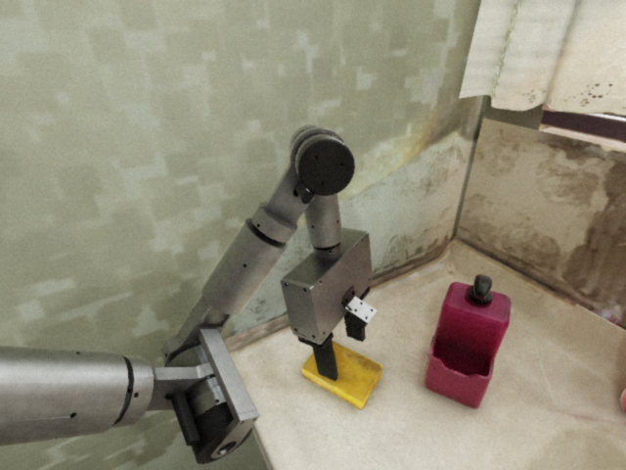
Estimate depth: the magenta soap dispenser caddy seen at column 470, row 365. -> approx. 0.505 metres
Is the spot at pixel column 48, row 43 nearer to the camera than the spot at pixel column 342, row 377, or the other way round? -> the spot at pixel column 48, row 43
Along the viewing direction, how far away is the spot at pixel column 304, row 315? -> approx. 0.409 metres
